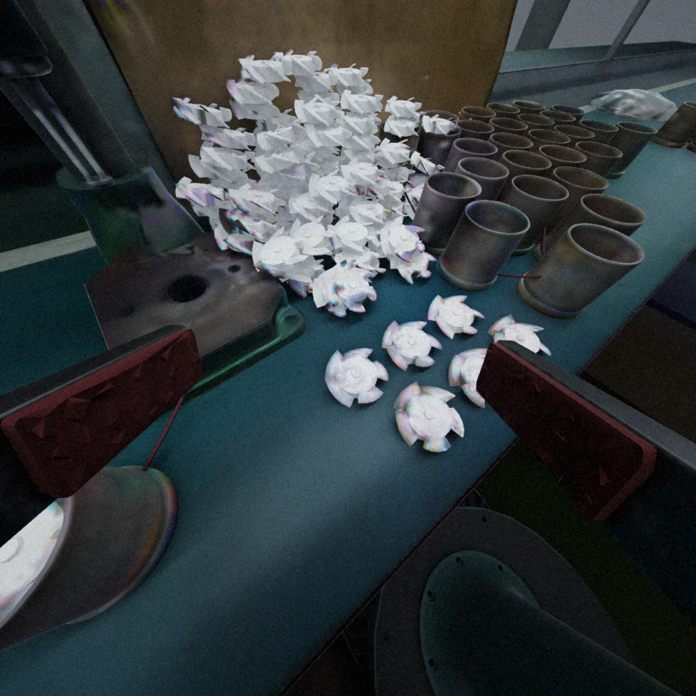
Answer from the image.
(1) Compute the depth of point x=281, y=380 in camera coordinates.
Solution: About 7.1 inches.
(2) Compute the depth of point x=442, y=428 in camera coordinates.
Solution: About 6.2 inches.
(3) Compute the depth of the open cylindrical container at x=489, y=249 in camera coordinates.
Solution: About 8.1 inches.
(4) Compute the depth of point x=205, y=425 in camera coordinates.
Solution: About 6.3 inches.
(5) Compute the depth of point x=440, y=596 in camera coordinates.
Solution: About 17.5 inches.
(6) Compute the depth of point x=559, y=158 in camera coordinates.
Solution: About 12.6 inches.
